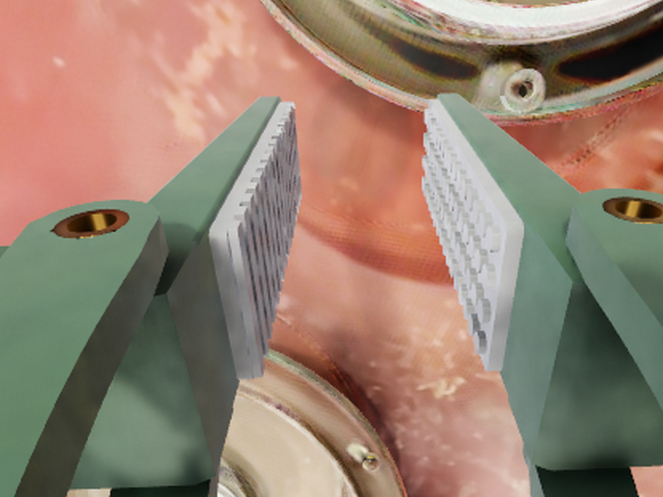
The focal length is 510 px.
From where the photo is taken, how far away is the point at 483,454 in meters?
0.21

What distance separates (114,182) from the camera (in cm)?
20.9

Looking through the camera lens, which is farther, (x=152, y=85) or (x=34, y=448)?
(x=152, y=85)

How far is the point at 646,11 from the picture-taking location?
14.1cm

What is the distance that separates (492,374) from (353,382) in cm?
5.8

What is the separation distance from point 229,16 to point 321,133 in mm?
49

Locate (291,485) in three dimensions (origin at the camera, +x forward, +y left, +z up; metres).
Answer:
(0.221, 0.018, -0.106)

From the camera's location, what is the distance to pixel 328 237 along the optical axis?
0.655ft

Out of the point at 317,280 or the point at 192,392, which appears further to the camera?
the point at 317,280

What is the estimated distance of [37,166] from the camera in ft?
0.70

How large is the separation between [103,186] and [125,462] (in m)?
0.18

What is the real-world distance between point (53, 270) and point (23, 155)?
0.20 m

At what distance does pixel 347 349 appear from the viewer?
0.21 m

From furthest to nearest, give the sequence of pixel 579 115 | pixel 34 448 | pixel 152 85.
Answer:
pixel 152 85 → pixel 579 115 → pixel 34 448

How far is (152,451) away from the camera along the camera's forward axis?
5.2cm

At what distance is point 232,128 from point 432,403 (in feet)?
0.52

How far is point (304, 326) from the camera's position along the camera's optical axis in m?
0.21

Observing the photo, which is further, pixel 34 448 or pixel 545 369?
pixel 545 369

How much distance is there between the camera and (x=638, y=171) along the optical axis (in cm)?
17.4

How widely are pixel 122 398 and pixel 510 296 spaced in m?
0.04

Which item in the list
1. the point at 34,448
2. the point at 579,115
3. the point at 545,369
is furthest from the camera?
the point at 579,115

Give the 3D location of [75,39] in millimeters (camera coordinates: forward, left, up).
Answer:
(199, 90, 74)

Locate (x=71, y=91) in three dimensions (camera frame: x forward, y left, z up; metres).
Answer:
(0.204, 0.095, 0.057)
